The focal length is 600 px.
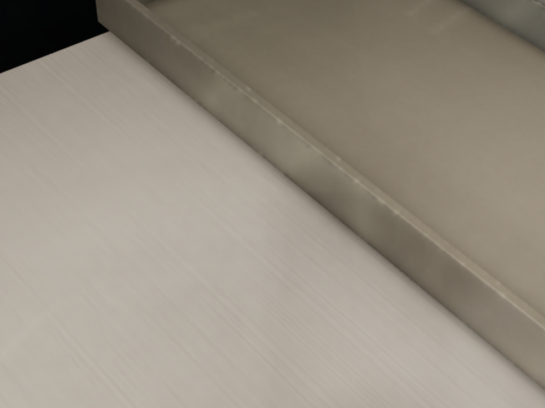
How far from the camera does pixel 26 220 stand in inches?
12.32

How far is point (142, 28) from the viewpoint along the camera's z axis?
38.8 centimetres

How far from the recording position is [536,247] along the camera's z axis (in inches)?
13.29

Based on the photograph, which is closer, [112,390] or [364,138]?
[112,390]

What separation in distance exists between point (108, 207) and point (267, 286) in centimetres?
9.5

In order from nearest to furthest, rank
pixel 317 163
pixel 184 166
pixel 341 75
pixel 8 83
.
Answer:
pixel 317 163 < pixel 184 166 < pixel 8 83 < pixel 341 75

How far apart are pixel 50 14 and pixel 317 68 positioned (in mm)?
208

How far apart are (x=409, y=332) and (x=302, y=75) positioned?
195 mm

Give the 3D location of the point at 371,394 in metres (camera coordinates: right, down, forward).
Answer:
(0.045, 0.088, 0.274)

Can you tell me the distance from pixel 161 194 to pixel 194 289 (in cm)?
6.4

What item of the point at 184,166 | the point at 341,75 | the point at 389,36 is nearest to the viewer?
the point at 184,166

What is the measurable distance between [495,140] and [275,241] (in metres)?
0.173

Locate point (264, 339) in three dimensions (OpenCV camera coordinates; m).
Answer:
(-0.004, 0.064, 0.286)

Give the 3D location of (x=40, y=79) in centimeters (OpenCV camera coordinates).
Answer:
(-14.2, -7.6, 38.2)

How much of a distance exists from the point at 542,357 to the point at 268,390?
0.422ft

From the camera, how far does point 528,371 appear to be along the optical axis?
28.6 cm

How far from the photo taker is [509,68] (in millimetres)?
449

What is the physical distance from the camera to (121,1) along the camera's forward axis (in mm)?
390

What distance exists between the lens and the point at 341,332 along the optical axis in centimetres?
29.3

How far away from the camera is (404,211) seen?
300mm

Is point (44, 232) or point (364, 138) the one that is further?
point (364, 138)

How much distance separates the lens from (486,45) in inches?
18.34

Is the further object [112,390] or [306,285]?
[306,285]
